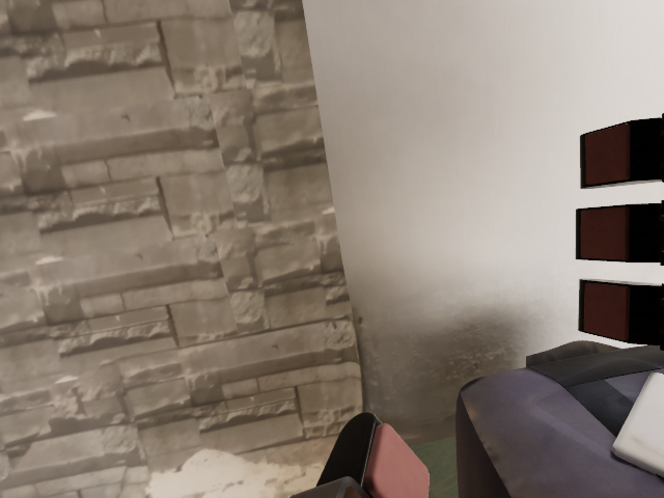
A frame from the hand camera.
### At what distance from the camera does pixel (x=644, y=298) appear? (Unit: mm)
155 mm

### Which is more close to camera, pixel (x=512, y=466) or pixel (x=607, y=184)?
Pixel (x=607, y=184)

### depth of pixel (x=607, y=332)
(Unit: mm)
163 mm

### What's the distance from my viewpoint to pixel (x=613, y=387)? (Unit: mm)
323 mm

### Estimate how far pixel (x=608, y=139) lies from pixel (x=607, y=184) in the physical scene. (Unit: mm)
20 mm

